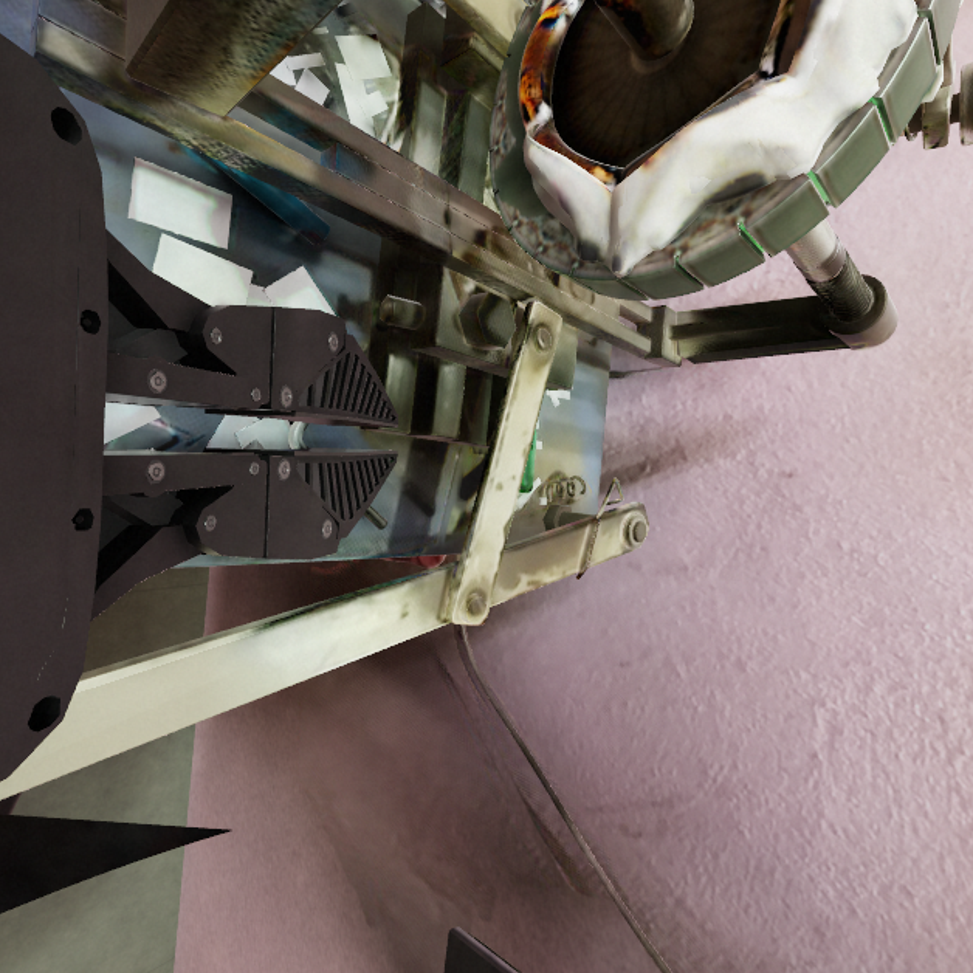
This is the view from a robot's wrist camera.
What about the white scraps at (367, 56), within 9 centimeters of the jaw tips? No.
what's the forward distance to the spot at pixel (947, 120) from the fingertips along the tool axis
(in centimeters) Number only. 5.3
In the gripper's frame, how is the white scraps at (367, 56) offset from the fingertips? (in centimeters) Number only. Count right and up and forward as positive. (-0.5, 15.1, 1.7)
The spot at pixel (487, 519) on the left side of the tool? No.
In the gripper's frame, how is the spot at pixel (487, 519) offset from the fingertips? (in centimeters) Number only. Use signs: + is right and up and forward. (4.3, -3.1, 1.9)
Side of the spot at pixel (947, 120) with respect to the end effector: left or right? right
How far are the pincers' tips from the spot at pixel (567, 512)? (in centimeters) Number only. 14.4
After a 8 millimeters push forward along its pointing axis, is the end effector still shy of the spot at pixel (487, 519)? Yes.
